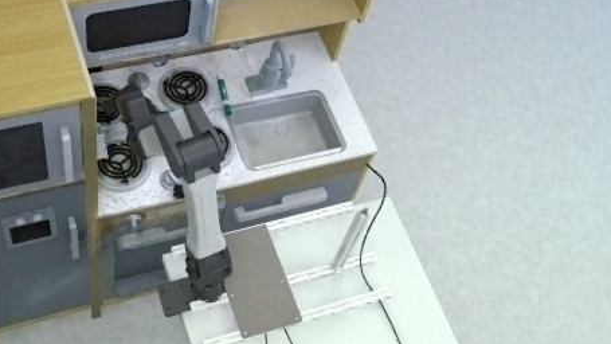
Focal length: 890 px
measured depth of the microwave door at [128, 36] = 1.83 meters
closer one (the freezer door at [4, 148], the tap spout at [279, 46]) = The freezer door
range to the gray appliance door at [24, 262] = 2.01 meters
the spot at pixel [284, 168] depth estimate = 2.09 meters
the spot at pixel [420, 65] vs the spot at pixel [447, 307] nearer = The spot at pixel [447, 307]
